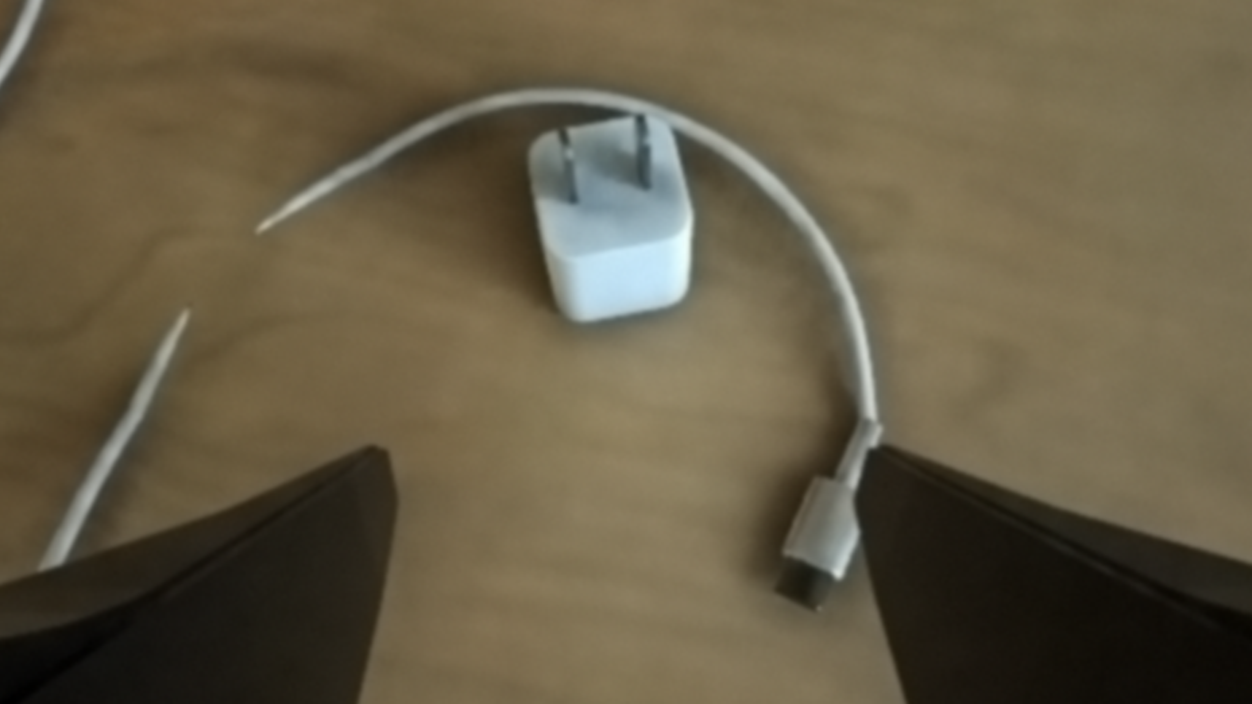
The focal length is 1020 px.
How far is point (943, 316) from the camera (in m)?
0.191
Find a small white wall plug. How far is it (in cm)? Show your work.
Pixel: (605, 265)
Endpoints: (596, 122), (632, 312)
Apparent span = √((632 − 596)² + (312 − 122)²) = 193 px
Actual span ≈ 3.6 cm
Depth = focal length × actual span / apparent span = 1020 × 3.6 / 193 = 19.0 cm
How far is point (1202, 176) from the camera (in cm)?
20.0
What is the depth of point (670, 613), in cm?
17.2
